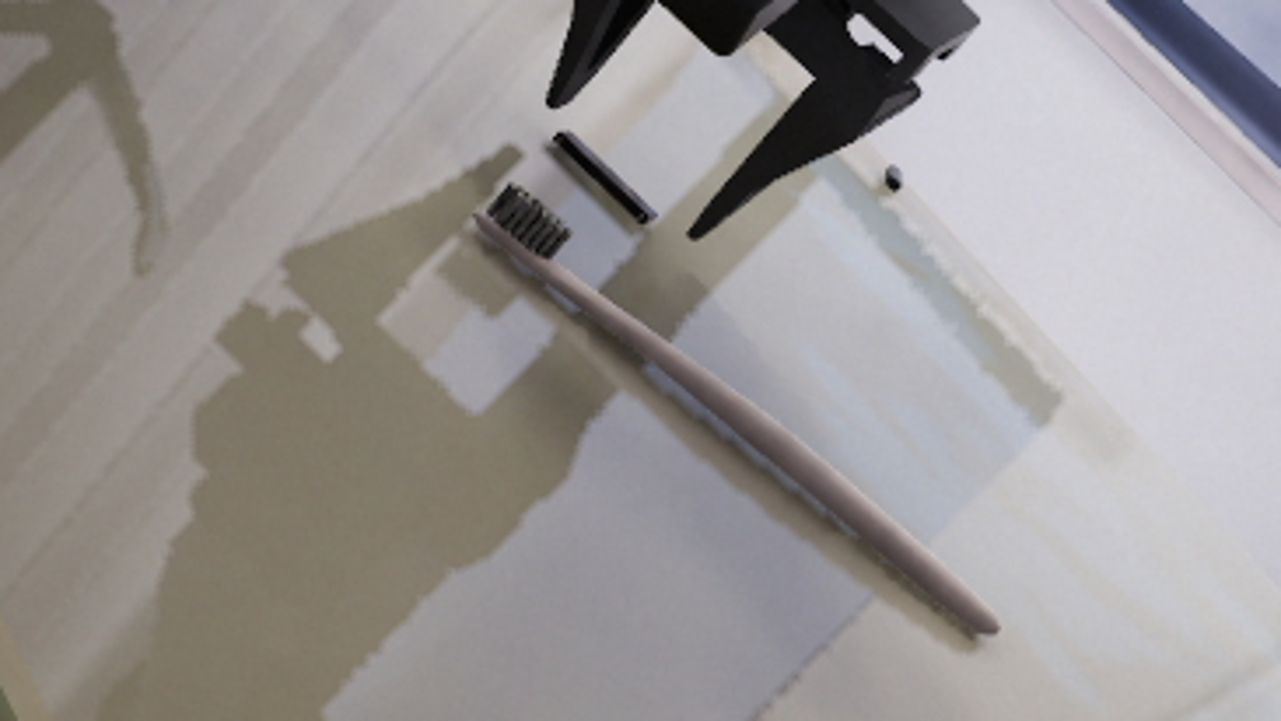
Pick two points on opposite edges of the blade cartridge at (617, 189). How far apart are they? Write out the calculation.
Physical size ≈ 3.9 cm
Edges: (559, 133), (650, 220)
Size in the image = √((650 − 559)² + (220 − 133)²) = 126 px
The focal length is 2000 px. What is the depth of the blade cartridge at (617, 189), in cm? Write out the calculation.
Depth = focal length × physical size / size in the image = 2000 × 3.9 / 126 = 61.9 cm
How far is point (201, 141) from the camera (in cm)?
41.1
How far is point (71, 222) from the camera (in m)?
0.34
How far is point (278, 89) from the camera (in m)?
0.47
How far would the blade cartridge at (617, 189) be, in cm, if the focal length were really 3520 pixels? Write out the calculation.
Depth = focal length × physical size / size in the image = 3520 × 3.9 / 126 = 109.0 cm
